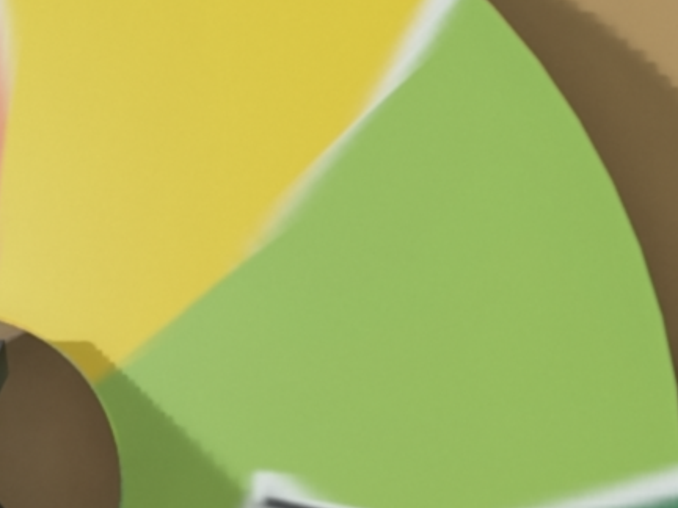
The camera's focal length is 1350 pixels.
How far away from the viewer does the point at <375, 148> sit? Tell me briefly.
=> 110 mm or so.
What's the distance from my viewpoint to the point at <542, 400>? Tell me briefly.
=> Estimated at 108 mm.
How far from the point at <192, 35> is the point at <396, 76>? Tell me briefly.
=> About 17 mm apart.
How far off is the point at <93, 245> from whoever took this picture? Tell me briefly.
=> Looks like 111 mm.
